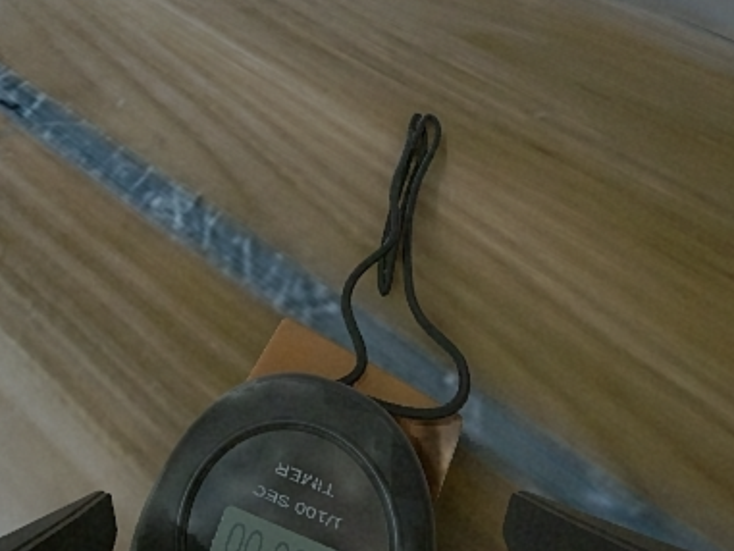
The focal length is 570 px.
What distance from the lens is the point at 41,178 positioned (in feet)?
0.694

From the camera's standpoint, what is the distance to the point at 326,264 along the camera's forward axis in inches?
8.50

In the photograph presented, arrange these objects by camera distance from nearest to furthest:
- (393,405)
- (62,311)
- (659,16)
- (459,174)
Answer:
(393,405) < (62,311) < (459,174) < (659,16)

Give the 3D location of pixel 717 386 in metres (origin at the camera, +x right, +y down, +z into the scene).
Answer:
(0.115, 0.035, 0.220)

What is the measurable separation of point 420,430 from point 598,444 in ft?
0.253

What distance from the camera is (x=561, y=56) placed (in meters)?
0.293

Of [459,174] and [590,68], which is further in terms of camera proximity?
[590,68]

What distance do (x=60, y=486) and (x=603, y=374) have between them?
0.178 metres

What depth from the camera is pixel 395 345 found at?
206 millimetres

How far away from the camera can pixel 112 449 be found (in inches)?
6.83

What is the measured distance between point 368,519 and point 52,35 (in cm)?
25.8

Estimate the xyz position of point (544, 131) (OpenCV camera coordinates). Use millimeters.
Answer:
(77, -66, 266)

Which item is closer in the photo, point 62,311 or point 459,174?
point 62,311

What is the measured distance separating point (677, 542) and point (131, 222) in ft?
0.664

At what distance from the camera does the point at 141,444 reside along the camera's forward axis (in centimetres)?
17.6

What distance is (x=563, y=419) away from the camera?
0.205 meters

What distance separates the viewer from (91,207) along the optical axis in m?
0.210

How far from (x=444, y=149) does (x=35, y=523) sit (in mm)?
210

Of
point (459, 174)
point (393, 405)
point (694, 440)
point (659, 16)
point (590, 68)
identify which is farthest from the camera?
point (659, 16)

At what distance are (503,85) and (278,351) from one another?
0.610 ft

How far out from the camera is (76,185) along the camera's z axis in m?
0.213

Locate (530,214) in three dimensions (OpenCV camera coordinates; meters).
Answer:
(0.064, -0.026, 0.243)
